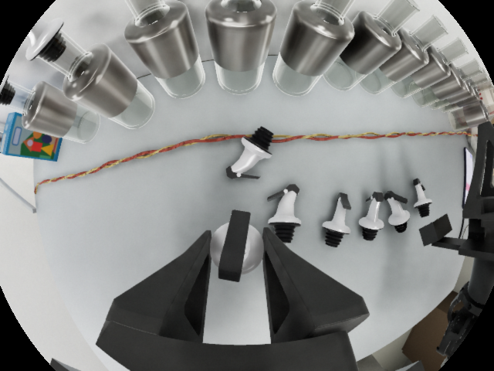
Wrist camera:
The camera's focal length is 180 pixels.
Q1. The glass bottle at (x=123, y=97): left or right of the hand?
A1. I'd say left.

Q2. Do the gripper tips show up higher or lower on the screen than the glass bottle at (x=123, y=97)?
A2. The gripper tips are lower in the image.

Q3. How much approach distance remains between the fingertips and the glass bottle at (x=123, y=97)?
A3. 6.5 centimeters along the approach axis.

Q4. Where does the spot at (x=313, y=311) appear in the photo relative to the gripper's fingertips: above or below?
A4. The spot at (x=313, y=311) appears below the gripper's fingertips in the photo.

